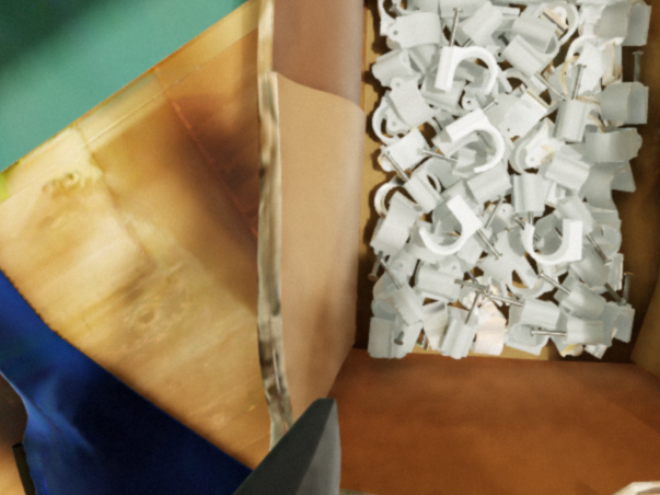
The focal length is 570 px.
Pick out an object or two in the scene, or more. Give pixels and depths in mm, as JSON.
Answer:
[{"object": "blue cloth", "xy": [108, 450], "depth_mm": 293}, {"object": "white plastic clip", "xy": [459, 210], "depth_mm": 216}, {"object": "white clips", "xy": [513, 33], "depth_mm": 219}]

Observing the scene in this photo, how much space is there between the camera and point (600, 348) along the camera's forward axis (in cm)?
23.7

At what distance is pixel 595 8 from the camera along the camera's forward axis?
0.721ft

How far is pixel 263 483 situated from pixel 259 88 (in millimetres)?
100

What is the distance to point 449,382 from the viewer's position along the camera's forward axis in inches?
9.12

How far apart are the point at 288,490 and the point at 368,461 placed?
0.379 ft

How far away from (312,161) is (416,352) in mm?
131

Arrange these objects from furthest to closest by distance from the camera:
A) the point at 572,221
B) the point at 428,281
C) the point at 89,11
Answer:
1. the point at 89,11
2. the point at 428,281
3. the point at 572,221

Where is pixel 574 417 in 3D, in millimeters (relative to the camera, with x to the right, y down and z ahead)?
(88, 61, 196)

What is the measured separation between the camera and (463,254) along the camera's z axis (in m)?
0.23

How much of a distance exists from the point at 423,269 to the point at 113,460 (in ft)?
0.58

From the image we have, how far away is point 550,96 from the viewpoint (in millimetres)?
238

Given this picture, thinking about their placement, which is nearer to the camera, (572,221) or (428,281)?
(572,221)

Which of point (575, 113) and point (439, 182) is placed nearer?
point (575, 113)

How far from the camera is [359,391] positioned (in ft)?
0.72

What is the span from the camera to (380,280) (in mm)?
249

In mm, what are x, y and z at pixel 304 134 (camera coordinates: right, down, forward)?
(-6, -32, 163)

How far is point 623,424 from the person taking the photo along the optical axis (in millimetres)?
188
